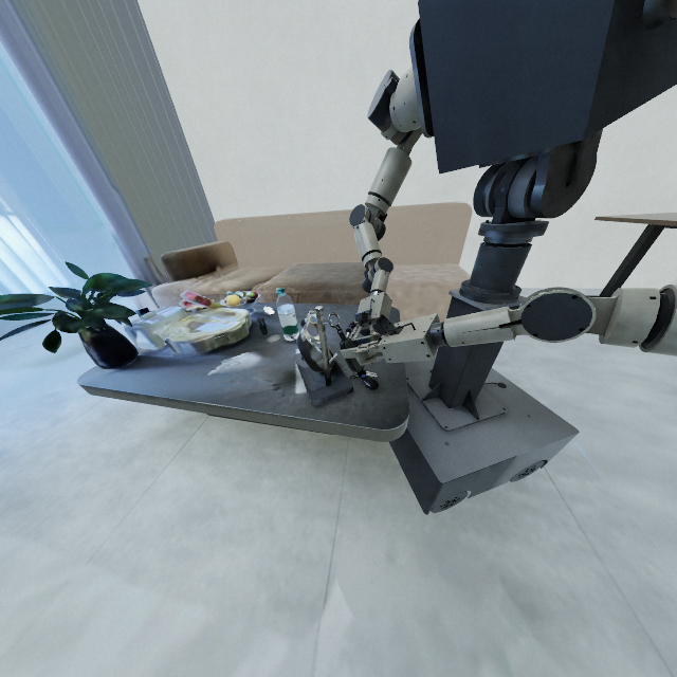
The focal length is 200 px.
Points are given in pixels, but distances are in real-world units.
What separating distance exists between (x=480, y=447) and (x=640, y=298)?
56.6 cm

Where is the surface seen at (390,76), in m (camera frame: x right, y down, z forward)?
(0.143, -0.716, 0.541)

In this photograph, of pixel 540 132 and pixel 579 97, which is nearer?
pixel 579 97

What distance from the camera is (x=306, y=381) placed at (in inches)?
24.19

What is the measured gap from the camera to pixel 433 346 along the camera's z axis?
0.303 m

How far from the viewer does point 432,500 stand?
0.599 metres

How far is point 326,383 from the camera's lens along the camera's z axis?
587 millimetres

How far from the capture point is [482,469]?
55.3 centimetres

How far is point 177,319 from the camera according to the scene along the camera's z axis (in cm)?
92.0

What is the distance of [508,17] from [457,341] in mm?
435

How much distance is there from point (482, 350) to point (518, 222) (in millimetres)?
326

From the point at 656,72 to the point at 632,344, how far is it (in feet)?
1.120

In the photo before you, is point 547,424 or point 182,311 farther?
point 182,311

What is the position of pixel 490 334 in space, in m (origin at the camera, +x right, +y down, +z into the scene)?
(0.191, -0.005, 0.249)

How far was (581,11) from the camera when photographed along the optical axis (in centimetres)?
21.5

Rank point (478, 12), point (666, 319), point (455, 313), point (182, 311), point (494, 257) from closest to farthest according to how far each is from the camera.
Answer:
point (666, 319) → point (478, 12) → point (494, 257) → point (455, 313) → point (182, 311)

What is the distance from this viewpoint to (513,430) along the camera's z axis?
0.639m
